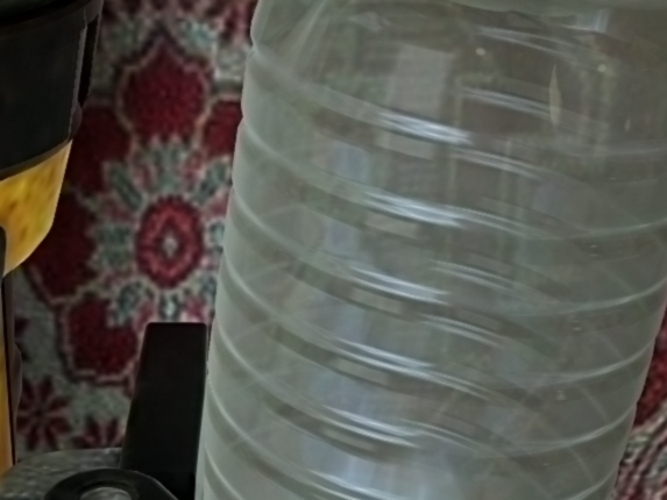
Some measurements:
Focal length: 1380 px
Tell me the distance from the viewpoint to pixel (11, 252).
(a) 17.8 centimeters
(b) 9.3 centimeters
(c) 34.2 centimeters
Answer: (a) 17.8 centimeters
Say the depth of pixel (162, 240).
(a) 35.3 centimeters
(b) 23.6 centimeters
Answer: (b) 23.6 centimeters
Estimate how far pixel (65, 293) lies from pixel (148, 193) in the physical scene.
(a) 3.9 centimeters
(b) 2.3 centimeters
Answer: (b) 2.3 centimeters
